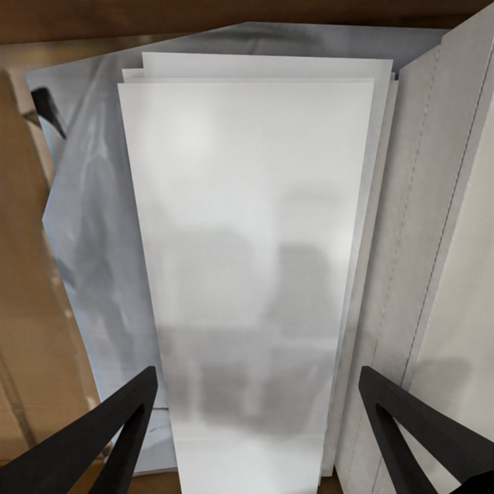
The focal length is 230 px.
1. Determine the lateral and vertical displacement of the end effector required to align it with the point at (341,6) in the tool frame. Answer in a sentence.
Depth aside, aligning with the point at (341,6) needs a move of 3.6 centimetres right and 16.4 centimetres up.
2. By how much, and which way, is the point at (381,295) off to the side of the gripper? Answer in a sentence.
The lateral shift required before the jaws line up with the point at (381,295) is 6.2 centimetres right.
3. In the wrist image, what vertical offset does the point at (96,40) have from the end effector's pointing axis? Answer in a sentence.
In the wrist camera image, the vertical offset of the point at (96,40) from the gripper's pointing line is 15.6 centimetres up.
